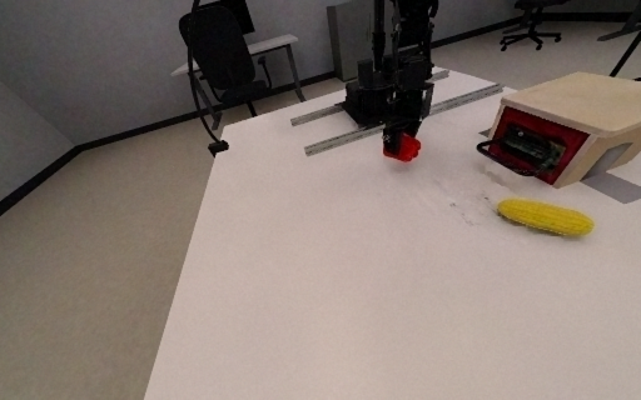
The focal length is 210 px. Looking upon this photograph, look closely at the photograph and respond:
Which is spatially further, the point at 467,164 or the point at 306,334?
the point at 467,164

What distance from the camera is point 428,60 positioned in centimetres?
27.4

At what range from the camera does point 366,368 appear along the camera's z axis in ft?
0.715

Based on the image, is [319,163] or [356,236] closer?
[356,236]

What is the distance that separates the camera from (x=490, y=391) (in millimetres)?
189

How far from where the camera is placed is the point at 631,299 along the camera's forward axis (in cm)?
21.5

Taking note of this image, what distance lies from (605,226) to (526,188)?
0.094 meters

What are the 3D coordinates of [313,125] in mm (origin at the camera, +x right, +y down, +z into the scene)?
(-22, -240, 662)

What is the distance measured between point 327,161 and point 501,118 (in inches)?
13.39

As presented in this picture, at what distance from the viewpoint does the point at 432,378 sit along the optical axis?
0.665 ft

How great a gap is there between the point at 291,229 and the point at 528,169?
1.398 ft

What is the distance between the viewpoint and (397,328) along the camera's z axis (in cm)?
23.7

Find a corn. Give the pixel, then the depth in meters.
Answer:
[530, 209], 0.276 meters

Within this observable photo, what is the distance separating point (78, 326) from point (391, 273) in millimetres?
1757

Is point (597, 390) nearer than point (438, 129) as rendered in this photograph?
Yes

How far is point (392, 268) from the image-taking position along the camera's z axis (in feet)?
0.943

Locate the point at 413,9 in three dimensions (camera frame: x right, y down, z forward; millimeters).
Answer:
(115, -235, 252)

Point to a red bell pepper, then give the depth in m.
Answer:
(408, 144), 0.358 m

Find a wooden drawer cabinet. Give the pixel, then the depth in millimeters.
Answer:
(561, 99), 312 millimeters

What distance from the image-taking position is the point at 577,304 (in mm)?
221
